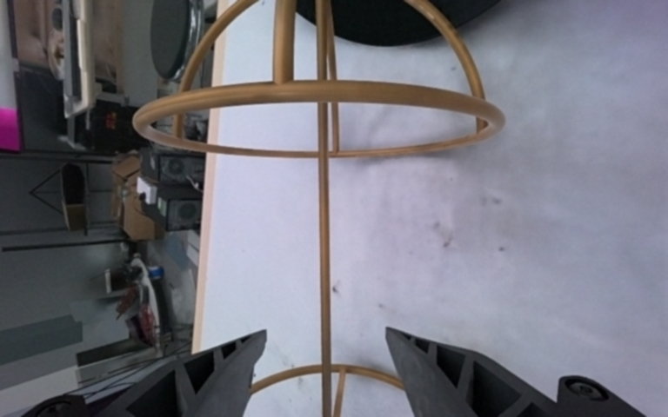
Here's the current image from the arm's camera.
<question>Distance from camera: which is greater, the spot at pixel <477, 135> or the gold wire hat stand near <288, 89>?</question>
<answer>The spot at pixel <477, 135>.</answer>
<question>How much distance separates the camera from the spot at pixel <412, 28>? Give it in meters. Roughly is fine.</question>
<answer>0.20 m.</answer>
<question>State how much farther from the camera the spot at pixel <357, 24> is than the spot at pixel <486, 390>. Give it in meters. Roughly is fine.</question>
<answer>0.16 m.</answer>
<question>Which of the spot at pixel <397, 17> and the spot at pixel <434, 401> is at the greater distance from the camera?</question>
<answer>The spot at pixel <397, 17>.</answer>
